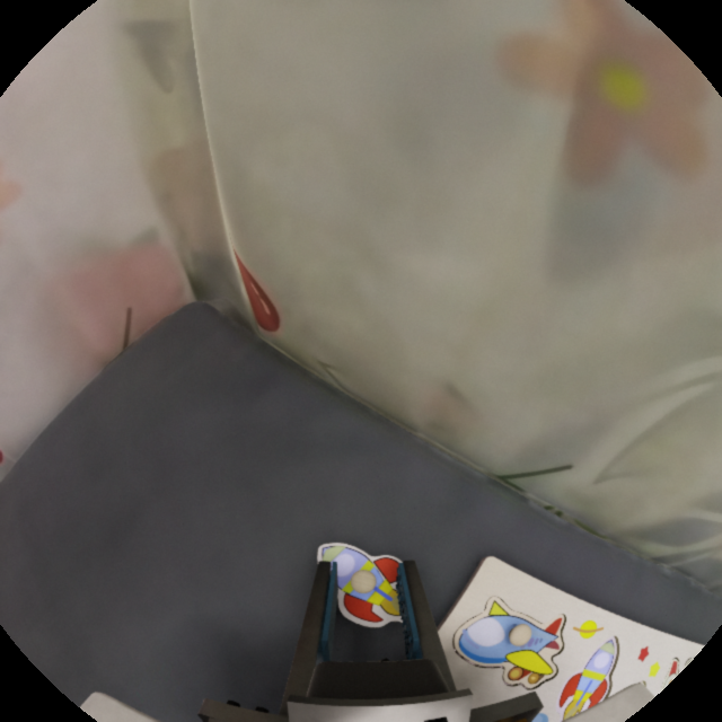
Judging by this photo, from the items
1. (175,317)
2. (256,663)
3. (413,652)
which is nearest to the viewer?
(413,652)

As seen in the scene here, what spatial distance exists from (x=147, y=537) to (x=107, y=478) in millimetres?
64

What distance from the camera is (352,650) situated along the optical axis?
115mm

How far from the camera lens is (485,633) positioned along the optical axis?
0.111 meters

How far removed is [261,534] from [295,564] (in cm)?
2.8

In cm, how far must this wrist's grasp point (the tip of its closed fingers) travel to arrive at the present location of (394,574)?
2.5

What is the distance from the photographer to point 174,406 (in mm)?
216

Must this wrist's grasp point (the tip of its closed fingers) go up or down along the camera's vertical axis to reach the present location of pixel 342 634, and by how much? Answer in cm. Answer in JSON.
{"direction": "down", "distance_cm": 4.3}

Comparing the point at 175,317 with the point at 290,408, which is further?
the point at 175,317

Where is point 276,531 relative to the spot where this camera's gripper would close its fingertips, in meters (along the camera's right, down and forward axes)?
(-0.053, -0.004, 0.034)

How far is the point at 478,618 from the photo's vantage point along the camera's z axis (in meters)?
0.118

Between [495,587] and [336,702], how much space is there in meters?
0.153

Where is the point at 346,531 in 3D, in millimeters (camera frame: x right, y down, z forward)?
(-8, 101, 162)

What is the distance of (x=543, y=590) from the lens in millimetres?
123

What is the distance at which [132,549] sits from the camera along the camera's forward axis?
0.458ft

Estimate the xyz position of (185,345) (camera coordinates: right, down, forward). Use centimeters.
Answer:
(-16.6, -1.4, 25.9)

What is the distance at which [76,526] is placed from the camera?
140 mm

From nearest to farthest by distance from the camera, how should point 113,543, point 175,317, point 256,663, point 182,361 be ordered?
1. point 256,663
2. point 113,543
3. point 182,361
4. point 175,317

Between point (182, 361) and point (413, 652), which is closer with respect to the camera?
point (413, 652)

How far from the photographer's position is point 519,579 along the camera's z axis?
130mm

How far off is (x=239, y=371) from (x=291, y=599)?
0.175 meters

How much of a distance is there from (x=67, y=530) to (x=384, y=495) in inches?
9.98

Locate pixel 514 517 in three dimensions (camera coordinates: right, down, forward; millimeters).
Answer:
(99, 100, 163)

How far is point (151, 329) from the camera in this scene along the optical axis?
274 mm

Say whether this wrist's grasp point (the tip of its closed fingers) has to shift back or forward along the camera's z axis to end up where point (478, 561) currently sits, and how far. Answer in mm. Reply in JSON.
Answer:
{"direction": "forward", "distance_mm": 20}

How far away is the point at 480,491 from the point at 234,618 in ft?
0.564
